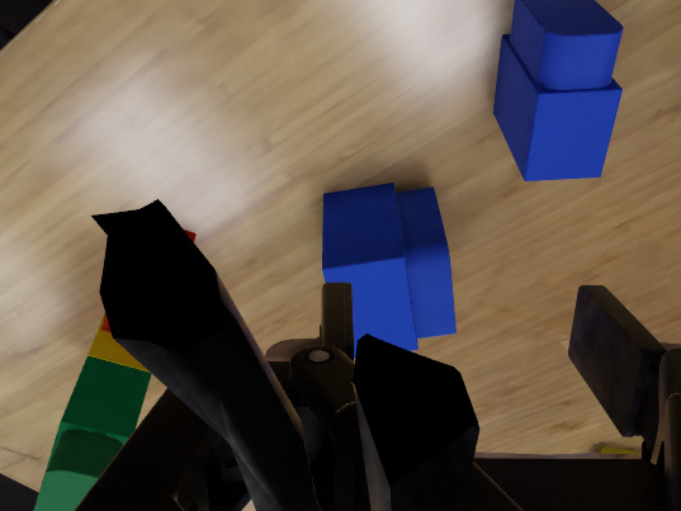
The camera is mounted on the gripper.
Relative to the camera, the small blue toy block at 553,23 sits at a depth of 22.2 centimetres.
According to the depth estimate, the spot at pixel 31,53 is 27.6 centimetres from the camera.
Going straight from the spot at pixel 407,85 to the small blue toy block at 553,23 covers 8.0 centimetres.
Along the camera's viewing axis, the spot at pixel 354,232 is 29.3 centimetres out.
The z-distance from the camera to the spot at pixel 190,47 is 27.5 centimetres.
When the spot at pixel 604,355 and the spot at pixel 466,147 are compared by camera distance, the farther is the spot at pixel 466,147.
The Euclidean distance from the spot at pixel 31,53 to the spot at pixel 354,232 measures 16.8 centimetres.
